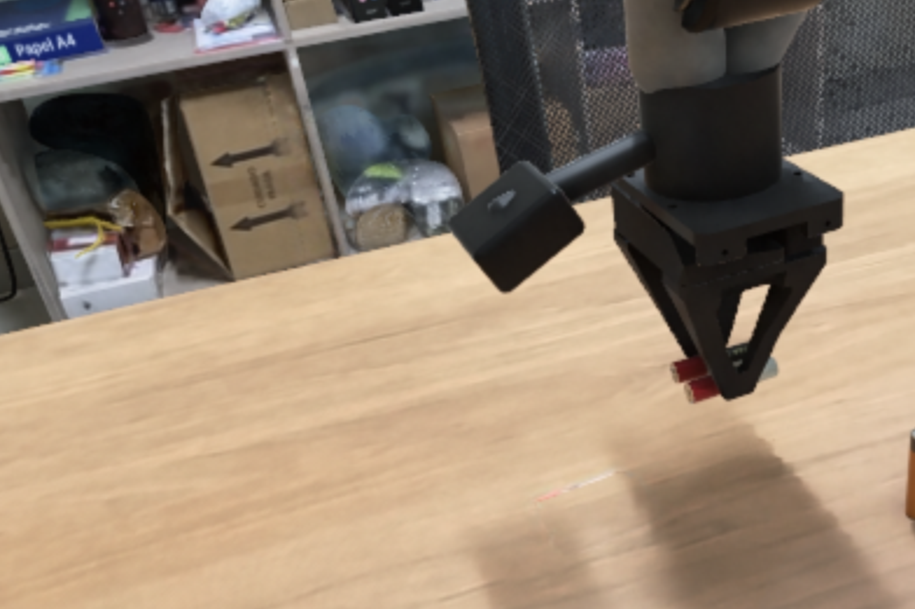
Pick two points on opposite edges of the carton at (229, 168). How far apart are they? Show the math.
Physical span ~ 28.4 cm
Edge pixels: (165, 185), (307, 149)
Span in pixels = sqrt((307 - 165)**2 + (185 - 149)**2) = 146 px
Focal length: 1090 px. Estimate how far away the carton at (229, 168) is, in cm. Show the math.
Distance = focal length * physical span / span in pixels = 1090 * 28.4 / 146 = 212.0 cm
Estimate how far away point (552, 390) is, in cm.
58.8
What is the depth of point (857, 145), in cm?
84.2
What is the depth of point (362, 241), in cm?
234.2
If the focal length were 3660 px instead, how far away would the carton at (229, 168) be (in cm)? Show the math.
Distance = focal length * physical span / span in pixels = 3660 * 28.4 / 146 = 711.9 cm
